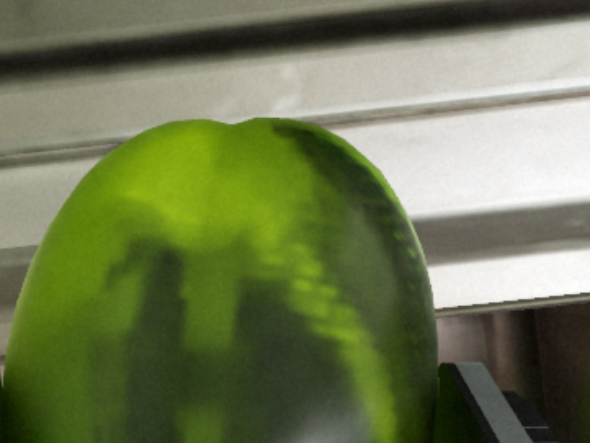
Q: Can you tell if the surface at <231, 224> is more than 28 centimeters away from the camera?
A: No.
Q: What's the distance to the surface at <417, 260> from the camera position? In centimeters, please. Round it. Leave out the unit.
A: 15
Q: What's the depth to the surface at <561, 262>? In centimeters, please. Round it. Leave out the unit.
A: 30
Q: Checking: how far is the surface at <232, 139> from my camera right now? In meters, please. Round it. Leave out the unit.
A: 0.16
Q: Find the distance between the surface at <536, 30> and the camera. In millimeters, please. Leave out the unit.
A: 293
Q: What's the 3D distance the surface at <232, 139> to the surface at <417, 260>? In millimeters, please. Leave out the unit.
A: 42
